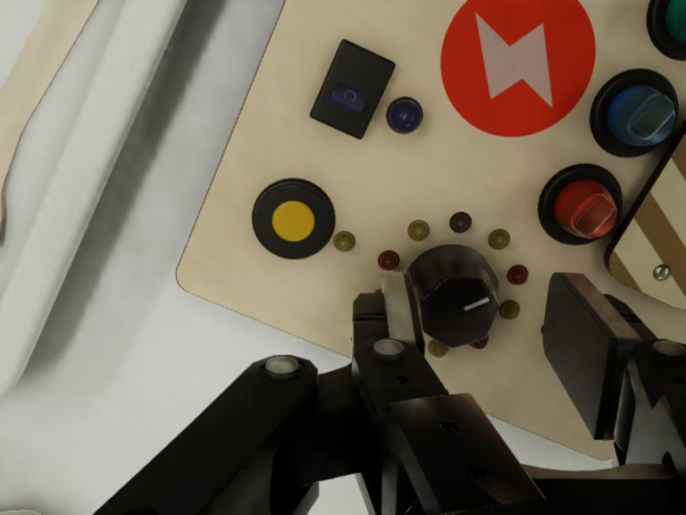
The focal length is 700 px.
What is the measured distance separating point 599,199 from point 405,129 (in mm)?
52

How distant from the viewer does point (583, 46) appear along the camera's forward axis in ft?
0.592

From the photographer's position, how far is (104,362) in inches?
9.51

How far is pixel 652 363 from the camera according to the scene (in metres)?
0.119

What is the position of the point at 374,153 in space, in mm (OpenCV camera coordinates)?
(9, -28, 189)

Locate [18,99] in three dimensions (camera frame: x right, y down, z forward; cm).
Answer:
(-9.5, -4.6, 20.5)

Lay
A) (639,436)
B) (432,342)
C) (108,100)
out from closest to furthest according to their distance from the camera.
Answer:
(639,436), (108,100), (432,342)

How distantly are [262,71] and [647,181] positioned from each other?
10.9 centimetres

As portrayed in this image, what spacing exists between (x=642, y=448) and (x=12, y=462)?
22.6 centimetres

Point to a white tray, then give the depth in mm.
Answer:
[113, 69], 179 mm

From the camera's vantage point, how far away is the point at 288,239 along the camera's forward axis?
0.195 m

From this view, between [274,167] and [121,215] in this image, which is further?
[121,215]

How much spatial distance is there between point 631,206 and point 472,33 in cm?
6.6

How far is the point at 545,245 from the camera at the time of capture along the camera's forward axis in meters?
0.198

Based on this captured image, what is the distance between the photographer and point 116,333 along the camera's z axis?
9.37 inches

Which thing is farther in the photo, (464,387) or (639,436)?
(464,387)

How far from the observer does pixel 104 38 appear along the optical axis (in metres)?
0.201

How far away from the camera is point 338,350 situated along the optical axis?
0.209 meters
